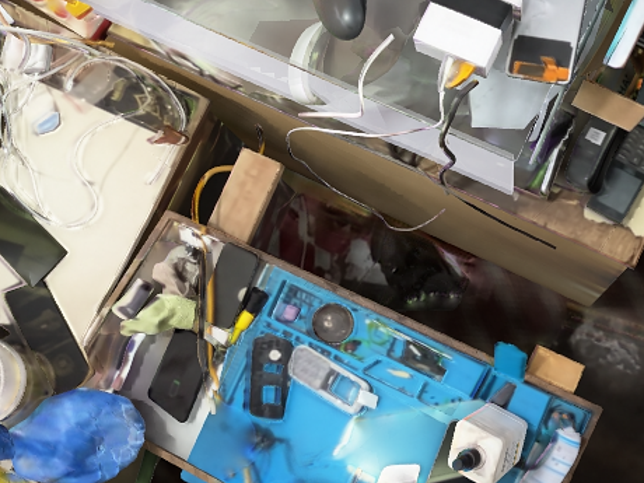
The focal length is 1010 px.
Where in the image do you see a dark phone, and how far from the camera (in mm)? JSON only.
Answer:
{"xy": [177, 394], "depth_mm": 1462}

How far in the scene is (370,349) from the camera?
1.41 m

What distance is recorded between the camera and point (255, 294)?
1.45m

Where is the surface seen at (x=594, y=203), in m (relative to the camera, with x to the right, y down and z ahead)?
(0.363, -0.050, 1.340)

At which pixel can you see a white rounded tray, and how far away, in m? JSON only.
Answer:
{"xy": [392, 473], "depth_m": 1.387}

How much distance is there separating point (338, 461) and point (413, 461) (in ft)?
0.35

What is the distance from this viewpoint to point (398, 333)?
138.8 cm

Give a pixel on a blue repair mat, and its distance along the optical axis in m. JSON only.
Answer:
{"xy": [294, 454], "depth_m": 1.428}

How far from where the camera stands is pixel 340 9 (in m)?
1.17

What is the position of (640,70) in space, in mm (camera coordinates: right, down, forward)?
(414, -222, 1300)

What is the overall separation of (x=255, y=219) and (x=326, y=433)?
0.33m

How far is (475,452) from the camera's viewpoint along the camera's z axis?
1.20 metres

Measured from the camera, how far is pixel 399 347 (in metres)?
1.40

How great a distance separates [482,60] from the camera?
111.4 centimetres

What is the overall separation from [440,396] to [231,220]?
1.302ft

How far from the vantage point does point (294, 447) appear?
56.24 inches

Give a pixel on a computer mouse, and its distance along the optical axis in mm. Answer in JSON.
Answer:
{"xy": [345, 20], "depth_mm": 1167}

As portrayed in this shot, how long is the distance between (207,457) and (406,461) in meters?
0.29

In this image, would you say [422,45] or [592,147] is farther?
[592,147]

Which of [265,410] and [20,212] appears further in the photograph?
[20,212]

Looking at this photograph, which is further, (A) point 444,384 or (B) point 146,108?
(B) point 146,108
